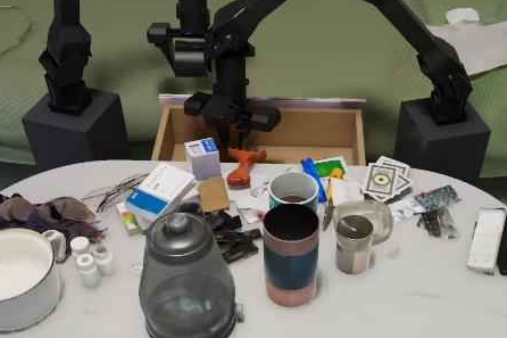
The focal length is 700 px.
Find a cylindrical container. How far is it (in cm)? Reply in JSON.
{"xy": [352, 266], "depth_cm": 110.4}
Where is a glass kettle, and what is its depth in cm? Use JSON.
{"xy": [193, 290], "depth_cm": 92.1}
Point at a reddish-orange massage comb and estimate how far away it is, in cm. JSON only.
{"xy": [250, 157], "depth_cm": 128.3}
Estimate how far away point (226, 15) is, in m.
1.226
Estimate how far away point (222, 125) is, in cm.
129.8
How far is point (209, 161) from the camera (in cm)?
124.0
